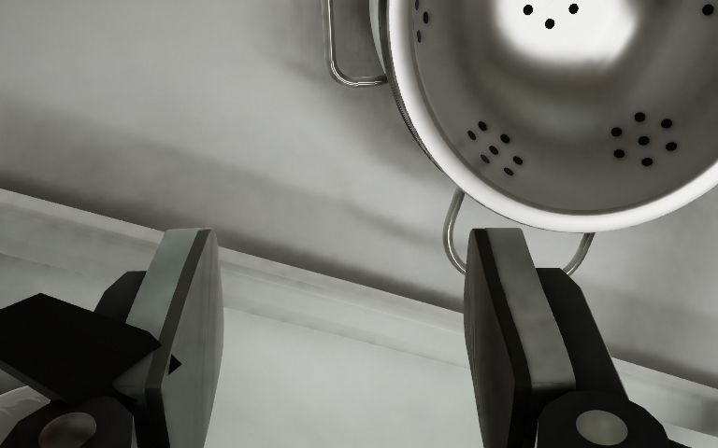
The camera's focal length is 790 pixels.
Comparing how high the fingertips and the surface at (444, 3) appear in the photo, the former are lower.
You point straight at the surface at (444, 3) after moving 0.022 meters to the right and 0.021 meters up.
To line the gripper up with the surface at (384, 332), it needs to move 0.008 meters to the right.
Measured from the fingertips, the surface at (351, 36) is 0.094 meters away.
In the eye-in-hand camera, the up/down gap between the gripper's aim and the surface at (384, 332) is 0.052 meters down.
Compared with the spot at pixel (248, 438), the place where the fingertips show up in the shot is higher.
